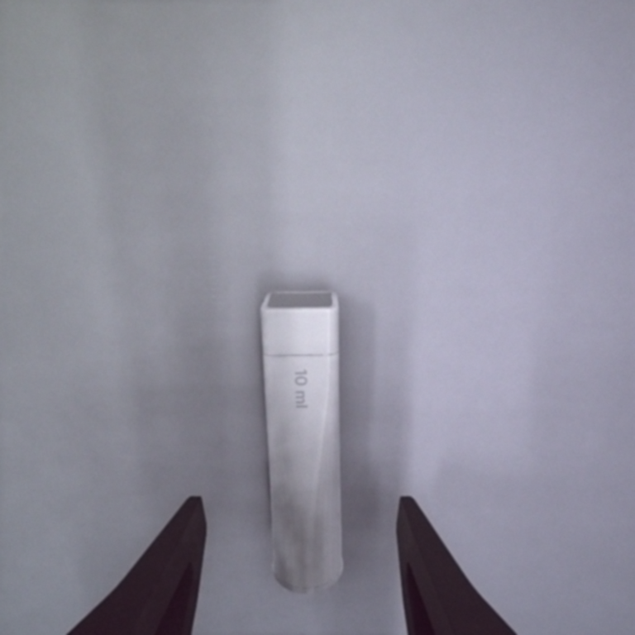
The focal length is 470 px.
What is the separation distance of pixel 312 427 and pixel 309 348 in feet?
0.073

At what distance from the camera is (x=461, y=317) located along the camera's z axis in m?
0.137

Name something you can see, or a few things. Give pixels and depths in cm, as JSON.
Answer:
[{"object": "white tube", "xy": [303, 376], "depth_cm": 12.0}]

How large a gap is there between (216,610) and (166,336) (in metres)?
0.106

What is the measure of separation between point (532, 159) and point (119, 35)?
0.357 ft

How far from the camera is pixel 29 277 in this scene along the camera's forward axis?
13.4 cm

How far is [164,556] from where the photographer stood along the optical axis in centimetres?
9.7

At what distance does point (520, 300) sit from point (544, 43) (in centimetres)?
6.6

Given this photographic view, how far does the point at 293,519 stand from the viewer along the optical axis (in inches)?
5.22

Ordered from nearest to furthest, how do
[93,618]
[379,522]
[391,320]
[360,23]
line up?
1. [93,618]
2. [360,23]
3. [391,320]
4. [379,522]

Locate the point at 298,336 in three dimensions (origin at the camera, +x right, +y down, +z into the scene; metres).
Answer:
(-0.005, 0.005, 0.118)

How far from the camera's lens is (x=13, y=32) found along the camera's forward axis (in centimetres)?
11.5

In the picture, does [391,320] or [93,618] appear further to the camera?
[391,320]

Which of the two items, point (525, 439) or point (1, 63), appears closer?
point (1, 63)

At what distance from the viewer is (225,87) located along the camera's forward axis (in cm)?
11.9

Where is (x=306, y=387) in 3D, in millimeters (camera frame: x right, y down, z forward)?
(-3, 18, 121)

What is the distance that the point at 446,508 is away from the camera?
15.7 cm

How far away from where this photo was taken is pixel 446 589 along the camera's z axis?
88 mm
